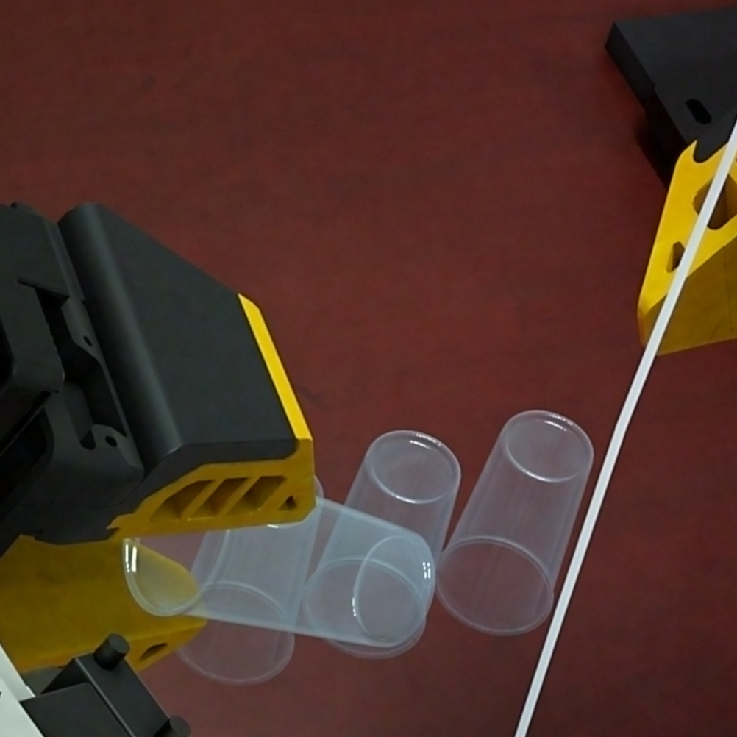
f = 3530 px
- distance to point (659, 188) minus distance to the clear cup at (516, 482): 16.3 centimetres
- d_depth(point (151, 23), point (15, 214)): 43.2 centimetres
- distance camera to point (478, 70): 104.0 centimetres
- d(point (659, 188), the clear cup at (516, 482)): 18.8 centimetres
